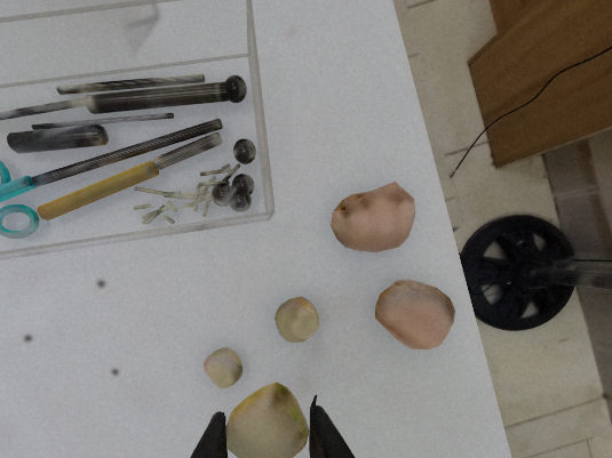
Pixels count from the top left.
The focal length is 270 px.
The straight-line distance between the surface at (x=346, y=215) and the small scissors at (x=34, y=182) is 15.7 cm.
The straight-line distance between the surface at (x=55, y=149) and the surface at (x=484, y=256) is 104.6 cm.
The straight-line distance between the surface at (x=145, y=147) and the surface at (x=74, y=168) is 3.7 cm.
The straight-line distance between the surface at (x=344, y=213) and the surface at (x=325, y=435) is 9.4 cm.
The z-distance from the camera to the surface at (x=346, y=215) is 13.6 cm.
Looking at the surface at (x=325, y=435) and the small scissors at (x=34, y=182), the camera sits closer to the surface at (x=325, y=435).
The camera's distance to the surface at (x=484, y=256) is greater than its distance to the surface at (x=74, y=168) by 80.2 cm.
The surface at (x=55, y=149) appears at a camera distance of 12.2 cm.
